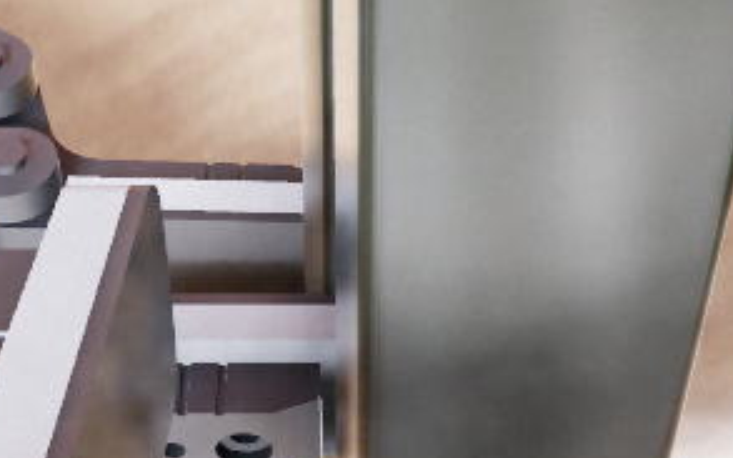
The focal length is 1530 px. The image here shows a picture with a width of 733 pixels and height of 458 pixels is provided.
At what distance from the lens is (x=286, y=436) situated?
17.0 cm

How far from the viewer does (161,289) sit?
0.122 meters

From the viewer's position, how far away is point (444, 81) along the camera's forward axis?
0.354 ft

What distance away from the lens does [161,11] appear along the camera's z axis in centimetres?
32.6

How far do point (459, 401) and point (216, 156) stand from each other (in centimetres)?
19.7

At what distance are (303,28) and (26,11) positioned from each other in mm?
194

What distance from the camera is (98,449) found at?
0.098m

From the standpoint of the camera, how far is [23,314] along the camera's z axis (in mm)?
103

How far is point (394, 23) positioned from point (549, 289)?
0.027m

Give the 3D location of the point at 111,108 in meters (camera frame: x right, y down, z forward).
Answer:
(-0.054, -0.025, 0.325)

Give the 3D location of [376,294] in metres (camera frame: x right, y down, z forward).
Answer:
(0.001, 0.005, 0.121)

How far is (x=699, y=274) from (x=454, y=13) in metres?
0.032

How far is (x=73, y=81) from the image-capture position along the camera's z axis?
32.7 centimetres

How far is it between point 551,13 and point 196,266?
0.297 feet

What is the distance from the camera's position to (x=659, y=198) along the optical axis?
0.378ft

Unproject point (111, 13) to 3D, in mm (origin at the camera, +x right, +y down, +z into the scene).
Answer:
(-54, -46, 327)

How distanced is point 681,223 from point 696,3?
0.020 metres

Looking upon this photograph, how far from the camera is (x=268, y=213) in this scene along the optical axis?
181 mm
